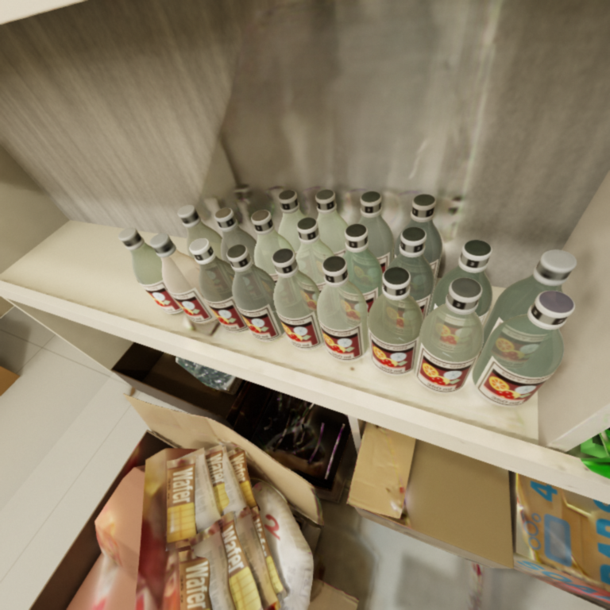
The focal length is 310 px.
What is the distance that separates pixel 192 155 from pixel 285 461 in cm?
74.5

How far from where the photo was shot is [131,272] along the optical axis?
0.709 m

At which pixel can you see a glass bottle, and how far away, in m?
(251, 307), 0.446 m

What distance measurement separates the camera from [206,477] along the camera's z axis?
49.4 cm

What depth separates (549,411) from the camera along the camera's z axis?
1.150 ft

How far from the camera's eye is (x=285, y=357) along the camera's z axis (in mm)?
495

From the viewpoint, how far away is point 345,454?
0.735 meters

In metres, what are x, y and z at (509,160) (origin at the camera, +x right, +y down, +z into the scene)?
(0.240, -0.169, 0.362)

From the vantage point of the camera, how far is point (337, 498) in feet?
2.488

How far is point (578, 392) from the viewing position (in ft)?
0.974

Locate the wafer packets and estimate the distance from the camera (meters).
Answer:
[224, 564], 0.422 meters

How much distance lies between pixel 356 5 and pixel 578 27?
0.199 meters

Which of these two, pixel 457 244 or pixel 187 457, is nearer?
pixel 457 244

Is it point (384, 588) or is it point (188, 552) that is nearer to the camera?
point (188, 552)

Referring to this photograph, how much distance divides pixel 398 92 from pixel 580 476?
17.78 inches

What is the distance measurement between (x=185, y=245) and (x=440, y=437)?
652 millimetres

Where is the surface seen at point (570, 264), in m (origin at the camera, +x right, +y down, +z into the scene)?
(0.258, -0.040, 0.300)

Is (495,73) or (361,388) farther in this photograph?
(361,388)

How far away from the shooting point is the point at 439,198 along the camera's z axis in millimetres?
431
